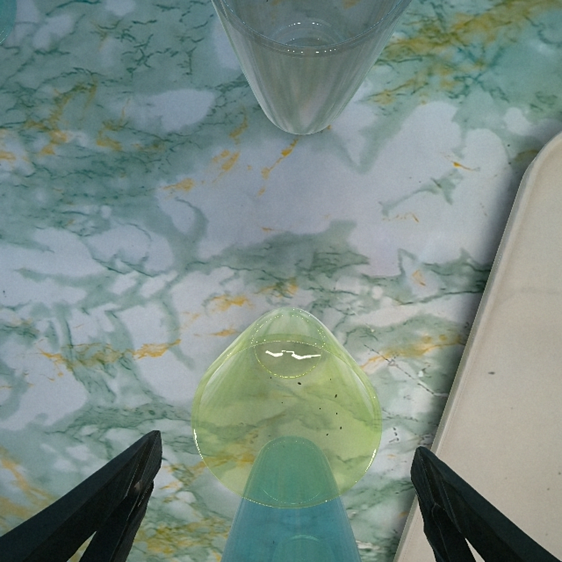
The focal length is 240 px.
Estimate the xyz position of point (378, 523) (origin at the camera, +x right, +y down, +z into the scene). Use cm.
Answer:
(7.6, 18.9, 18.8)

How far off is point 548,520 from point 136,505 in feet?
0.927

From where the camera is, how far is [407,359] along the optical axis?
168mm

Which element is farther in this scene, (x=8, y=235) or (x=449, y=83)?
(x=8, y=235)

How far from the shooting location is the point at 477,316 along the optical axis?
0.154m

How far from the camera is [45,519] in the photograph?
0.052 meters

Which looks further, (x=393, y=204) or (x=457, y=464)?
(x=457, y=464)

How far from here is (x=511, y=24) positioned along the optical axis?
0.450 ft

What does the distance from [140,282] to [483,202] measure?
0.231 meters

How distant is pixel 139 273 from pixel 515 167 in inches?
9.87

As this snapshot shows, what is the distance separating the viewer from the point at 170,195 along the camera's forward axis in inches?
6.29

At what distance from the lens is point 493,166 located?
5.83 inches

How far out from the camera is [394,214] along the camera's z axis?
155mm

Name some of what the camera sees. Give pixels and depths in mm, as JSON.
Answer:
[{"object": "bright green glass", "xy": [309, 402], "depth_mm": 149}]

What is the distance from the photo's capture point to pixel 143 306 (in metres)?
0.172

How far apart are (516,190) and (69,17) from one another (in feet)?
0.963

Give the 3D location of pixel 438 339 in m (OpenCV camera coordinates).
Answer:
(0.108, 0.040, 0.165)
